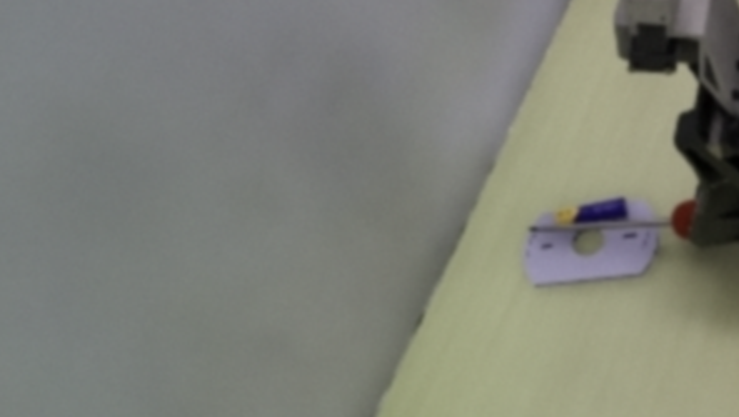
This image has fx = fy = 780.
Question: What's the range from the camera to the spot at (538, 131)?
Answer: approximately 62.2 centimetres

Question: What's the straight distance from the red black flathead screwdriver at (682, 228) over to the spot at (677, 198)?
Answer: approximately 6.5 centimetres

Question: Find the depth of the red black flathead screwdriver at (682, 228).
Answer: approximately 45.3 centimetres

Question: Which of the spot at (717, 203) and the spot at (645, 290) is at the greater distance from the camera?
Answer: the spot at (645, 290)

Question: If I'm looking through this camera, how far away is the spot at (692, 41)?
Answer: approximately 34.1 centimetres

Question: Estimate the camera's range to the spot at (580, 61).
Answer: approximately 65.0 centimetres

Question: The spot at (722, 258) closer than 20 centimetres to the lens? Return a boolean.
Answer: false

